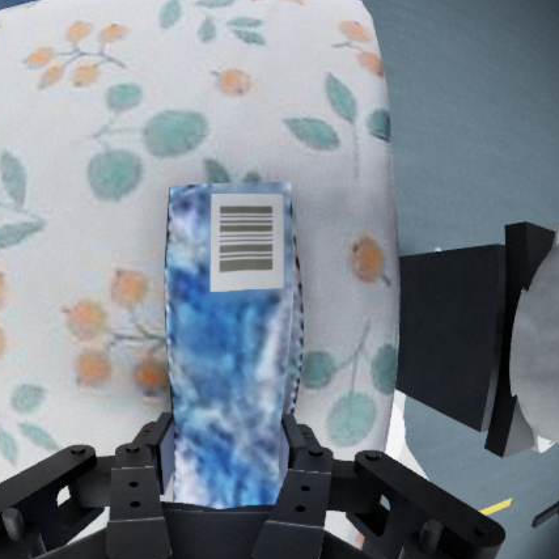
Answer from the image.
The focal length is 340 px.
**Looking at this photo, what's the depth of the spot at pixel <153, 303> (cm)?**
~15.8 cm

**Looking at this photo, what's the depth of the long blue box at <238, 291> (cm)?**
~13.1 cm

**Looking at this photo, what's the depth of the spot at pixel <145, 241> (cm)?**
~15.8 cm

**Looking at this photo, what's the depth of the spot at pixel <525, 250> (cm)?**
~20.0 cm

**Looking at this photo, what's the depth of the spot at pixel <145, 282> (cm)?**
~15.7 cm

